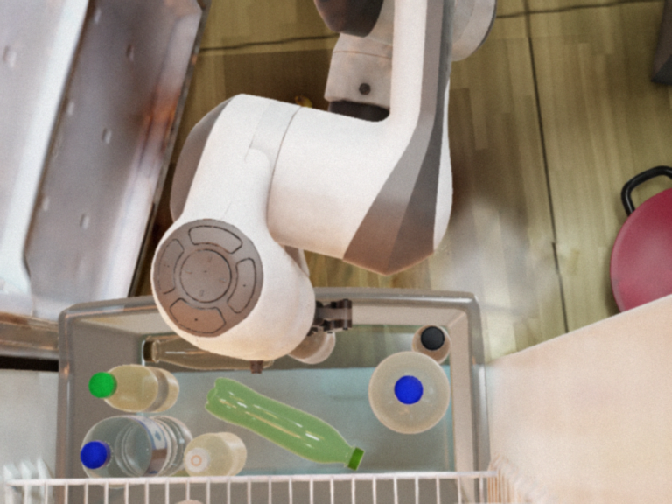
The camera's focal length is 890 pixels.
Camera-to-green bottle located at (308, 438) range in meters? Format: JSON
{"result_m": 1.20}
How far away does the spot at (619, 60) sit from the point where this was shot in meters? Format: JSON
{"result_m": 1.41}
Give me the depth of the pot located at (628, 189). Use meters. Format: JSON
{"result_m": 1.32}
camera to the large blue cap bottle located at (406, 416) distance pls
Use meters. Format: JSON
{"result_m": 0.97}
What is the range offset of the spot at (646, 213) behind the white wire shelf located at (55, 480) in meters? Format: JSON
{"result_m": 0.36}
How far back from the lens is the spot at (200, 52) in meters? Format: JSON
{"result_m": 1.48}
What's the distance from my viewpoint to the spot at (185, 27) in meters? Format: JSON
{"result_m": 1.38}
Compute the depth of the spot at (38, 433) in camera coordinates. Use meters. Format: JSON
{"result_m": 1.05}
